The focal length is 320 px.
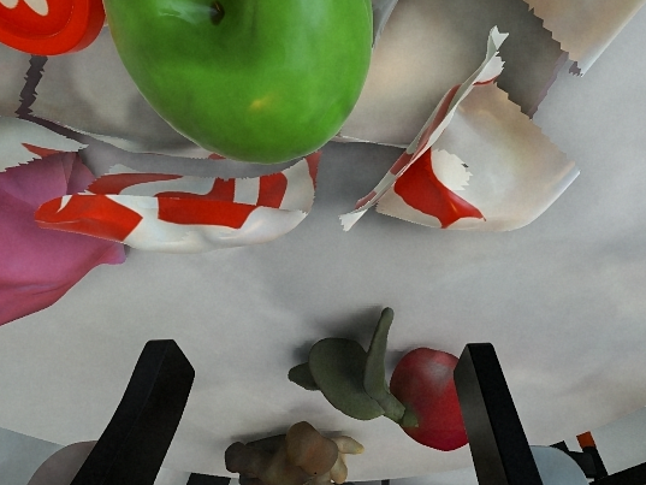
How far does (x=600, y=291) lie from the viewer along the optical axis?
21.3 cm

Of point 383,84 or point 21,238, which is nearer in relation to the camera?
point 383,84

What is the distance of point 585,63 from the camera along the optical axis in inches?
4.33

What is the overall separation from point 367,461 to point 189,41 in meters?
0.537

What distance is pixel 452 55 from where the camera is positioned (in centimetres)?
13.9

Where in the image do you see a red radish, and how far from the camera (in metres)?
[415,379], 0.247 metres

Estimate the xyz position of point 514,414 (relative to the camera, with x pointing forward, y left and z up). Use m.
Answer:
(0.074, -0.047, -0.042)

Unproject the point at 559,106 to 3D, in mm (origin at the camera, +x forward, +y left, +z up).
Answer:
(148, -118, 67)

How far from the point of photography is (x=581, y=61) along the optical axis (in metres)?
0.110

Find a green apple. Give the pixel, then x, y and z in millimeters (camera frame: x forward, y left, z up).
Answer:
[178, 0], at (83, 34, 58)

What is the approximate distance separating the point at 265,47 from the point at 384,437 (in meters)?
0.450

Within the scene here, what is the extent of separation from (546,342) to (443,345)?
85mm

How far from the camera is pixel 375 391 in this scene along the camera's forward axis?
0.243 m

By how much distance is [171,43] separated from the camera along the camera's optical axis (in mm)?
84

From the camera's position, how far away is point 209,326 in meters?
0.304

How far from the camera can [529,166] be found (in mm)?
139

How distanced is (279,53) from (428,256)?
0.171 m

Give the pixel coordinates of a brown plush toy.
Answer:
(268,465)

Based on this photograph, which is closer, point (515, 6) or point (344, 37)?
point (344, 37)

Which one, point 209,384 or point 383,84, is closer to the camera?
point 383,84
